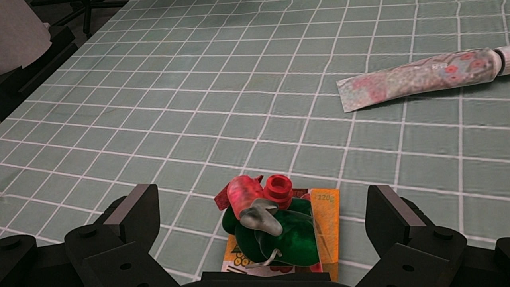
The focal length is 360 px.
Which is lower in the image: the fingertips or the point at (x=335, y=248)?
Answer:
The point at (x=335, y=248).
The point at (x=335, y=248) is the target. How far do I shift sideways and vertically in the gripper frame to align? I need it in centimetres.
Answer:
5.4 centimetres to the right; 7.8 centimetres down.
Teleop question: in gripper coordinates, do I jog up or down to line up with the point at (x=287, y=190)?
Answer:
Down.
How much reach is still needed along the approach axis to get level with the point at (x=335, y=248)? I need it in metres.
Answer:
Roughly 0.090 metres.
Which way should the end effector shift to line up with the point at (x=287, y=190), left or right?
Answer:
Right.
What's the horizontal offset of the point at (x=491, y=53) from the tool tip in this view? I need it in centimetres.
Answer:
22.2 centimetres to the right.
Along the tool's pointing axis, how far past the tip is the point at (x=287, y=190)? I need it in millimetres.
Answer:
Roughly 66 millimetres.
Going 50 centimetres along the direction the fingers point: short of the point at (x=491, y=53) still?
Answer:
Nope.
